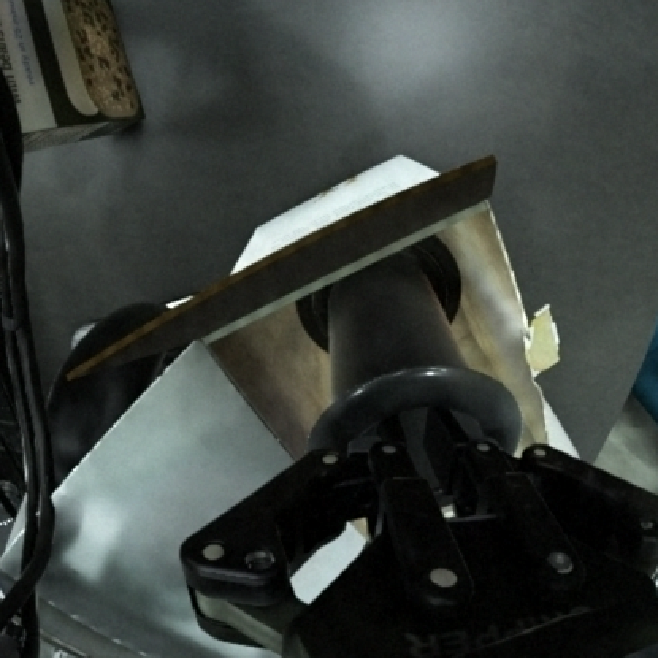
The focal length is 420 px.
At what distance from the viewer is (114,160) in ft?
0.84

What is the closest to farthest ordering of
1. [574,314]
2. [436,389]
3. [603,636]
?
[603,636] < [436,389] < [574,314]

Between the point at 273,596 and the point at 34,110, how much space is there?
0.648 feet

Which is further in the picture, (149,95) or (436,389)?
(149,95)

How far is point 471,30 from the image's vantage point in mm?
218

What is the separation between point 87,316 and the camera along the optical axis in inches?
12.46

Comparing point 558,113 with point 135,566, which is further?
point 558,113

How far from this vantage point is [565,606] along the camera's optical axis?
0.06m

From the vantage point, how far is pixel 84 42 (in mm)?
168

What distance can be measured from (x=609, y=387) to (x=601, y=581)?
38.4 cm

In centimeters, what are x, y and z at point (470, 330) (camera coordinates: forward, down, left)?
(32.6, 0.1, -11.5)

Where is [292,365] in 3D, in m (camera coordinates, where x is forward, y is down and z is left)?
(0.232, 0.020, 0.021)

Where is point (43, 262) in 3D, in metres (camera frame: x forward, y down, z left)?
(0.291, -0.058, 0.240)

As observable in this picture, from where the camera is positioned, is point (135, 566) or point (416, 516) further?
point (135, 566)

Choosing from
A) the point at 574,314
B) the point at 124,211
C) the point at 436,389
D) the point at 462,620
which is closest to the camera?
the point at 462,620

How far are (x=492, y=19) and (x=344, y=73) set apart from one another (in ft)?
0.37

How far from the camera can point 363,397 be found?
128 millimetres

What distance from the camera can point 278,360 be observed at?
0.21 metres

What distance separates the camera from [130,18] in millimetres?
206

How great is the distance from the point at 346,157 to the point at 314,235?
0.23 m

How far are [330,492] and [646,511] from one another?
8.9cm

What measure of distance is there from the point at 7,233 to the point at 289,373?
0.519 feet

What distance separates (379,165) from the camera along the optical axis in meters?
0.26
